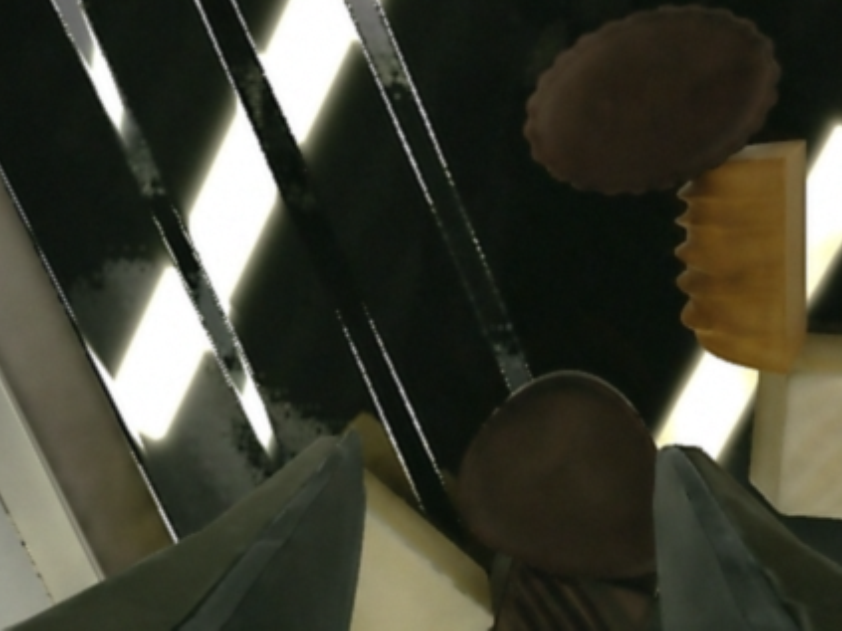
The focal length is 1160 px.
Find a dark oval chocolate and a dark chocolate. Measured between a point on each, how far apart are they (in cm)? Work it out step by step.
Dark oval chocolate: at (699, 82), depth ~ 16.4 cm
Dark chocolate: at (572, 464), depth ~ 17.7 cm
Offset across the image ~ 5.9 cm
Depth offset = 17.7 - 16.4 = 1.3 cm
Total distance = sqrt(offset across the image**2 + depth offset**2) = sqrt(5.9**2 + 1.3**2) = 6.0 cm
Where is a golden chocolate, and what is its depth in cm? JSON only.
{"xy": [753, 323], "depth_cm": 16.6}
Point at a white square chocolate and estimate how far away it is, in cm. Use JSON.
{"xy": [825, 460], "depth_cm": 17.5}
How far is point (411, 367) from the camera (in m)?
0.194
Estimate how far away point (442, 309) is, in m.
0.192
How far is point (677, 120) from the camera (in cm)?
16.5
